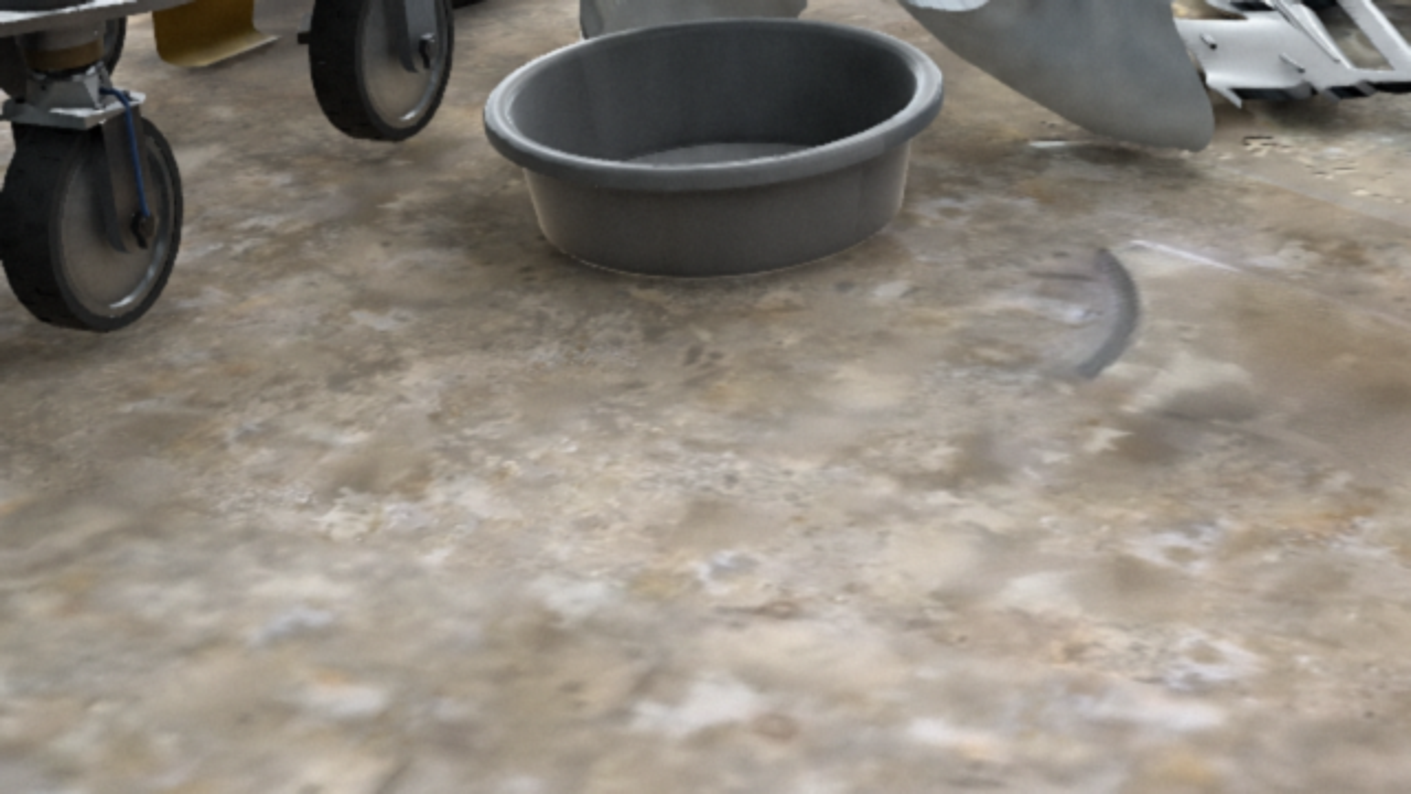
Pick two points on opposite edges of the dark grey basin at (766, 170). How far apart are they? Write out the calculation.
True span ≈ 31.4 cm
Edges: (492, 147), (910, 147)
Span in the image = 910 - 492 = 418 px
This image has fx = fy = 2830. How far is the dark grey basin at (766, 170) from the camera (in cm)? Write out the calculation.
Depth = focal length × true span / span in the image = 2830 × 31.4 / 418 = 212.6 cm
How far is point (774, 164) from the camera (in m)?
2.029
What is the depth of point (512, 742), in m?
1.541
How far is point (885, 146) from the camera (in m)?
2.070
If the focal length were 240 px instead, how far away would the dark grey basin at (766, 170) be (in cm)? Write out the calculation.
Depth = focal length × true span / span in the image = 240 × 31.4 / 418 = 18.0 cm
